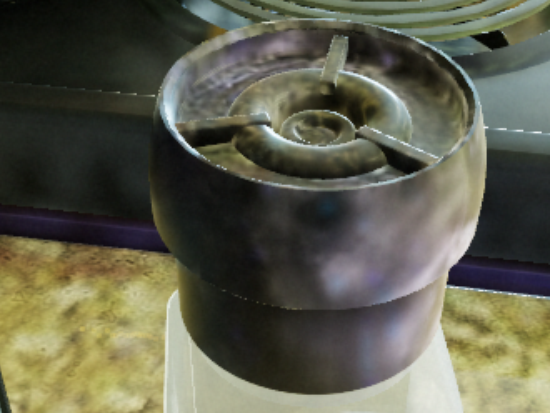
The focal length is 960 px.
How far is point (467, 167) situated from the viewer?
0.136 metres

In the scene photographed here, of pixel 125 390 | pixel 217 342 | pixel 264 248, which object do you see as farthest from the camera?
pixel 125 390

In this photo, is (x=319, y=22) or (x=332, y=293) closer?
(x=332, y=293)

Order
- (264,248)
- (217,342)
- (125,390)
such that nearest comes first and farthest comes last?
(264,248), (217,342), (125,390)

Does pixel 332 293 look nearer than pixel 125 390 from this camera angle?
Yes

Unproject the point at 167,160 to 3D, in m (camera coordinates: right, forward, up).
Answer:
(-0.015, 0.138, 0.007)

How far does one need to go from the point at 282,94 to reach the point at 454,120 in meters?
0.027

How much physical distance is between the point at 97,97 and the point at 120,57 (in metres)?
0.041

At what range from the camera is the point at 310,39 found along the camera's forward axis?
164 mm

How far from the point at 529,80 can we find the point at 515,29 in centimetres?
10.8

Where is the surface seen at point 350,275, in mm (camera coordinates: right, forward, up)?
(10, 133, -10)

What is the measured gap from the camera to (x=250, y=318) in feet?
0.476

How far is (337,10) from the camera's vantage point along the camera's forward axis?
41.1cm

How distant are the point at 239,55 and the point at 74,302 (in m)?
0.212

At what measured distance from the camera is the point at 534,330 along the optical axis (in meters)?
0.343

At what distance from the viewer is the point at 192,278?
0.496ft

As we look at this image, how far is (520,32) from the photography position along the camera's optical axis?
47.8 centimetres

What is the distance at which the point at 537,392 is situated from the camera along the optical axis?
0.320 meters

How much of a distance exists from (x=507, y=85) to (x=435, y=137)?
0.808ft

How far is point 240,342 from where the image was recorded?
0.491ft

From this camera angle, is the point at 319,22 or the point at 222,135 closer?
the point at 222,135

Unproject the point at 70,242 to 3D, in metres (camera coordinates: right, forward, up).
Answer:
(-0.082, 0.385, -0.015)

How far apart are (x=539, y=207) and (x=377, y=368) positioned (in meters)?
0.207
